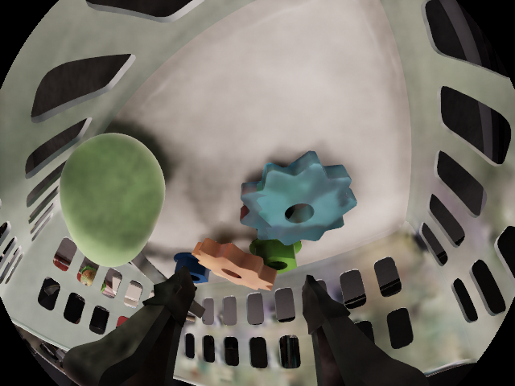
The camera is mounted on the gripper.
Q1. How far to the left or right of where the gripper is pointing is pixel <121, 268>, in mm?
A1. 119 millimetres left

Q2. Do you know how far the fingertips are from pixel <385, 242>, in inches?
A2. 3.7 inches

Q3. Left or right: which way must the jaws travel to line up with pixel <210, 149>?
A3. Left

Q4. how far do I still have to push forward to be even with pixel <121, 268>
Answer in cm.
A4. 2.9 centimetres

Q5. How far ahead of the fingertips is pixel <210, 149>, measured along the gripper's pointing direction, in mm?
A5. 6 millimetres

